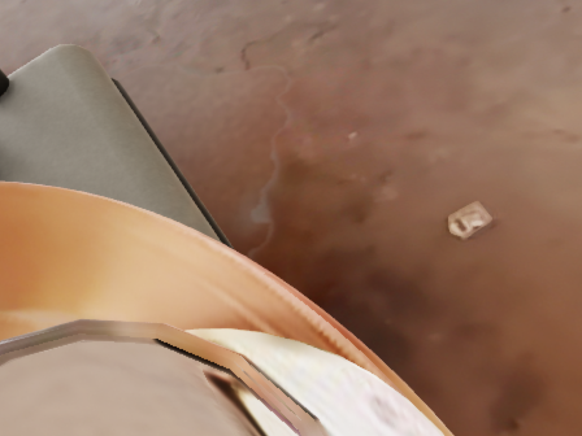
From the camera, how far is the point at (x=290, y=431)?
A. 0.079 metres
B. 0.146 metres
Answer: B. 0.146 metres
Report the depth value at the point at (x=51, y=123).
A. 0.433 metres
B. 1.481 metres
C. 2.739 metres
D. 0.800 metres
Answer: D. 0.800 metres
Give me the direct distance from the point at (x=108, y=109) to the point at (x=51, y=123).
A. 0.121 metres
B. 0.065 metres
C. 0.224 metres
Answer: B. 0.065 metres
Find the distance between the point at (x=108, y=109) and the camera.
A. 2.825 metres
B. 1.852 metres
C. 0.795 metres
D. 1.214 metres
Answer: C. 0.795 metres
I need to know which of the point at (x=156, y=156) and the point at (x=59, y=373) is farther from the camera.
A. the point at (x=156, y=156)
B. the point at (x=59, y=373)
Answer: A. the point at (x=156, y=156)
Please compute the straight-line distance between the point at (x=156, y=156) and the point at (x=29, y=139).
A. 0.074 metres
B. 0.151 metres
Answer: B. 0.151 metres
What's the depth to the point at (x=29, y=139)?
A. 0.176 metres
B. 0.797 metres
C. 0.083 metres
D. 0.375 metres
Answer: B. 0.797 metres
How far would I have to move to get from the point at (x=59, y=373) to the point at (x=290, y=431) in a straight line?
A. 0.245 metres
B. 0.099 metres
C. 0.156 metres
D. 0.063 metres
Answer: D. 0.063 metres
